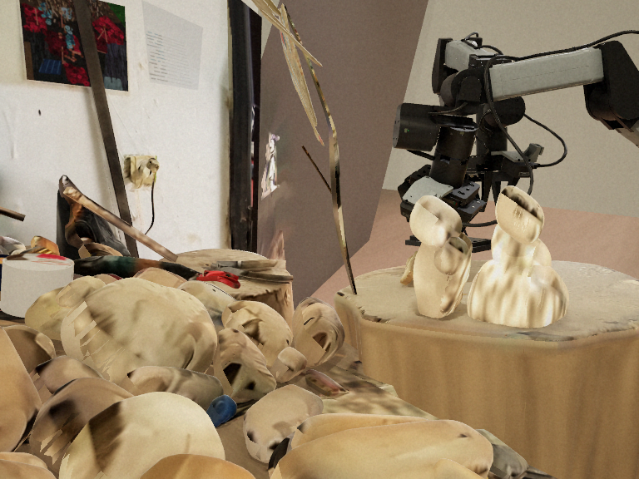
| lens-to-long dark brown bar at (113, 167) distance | 1599 millimeters |
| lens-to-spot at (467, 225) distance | 1052 millimeters |
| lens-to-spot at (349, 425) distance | 660 millimeters |
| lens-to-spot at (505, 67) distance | 1054 millimeters |
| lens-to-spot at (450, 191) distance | 1096 millimeters |
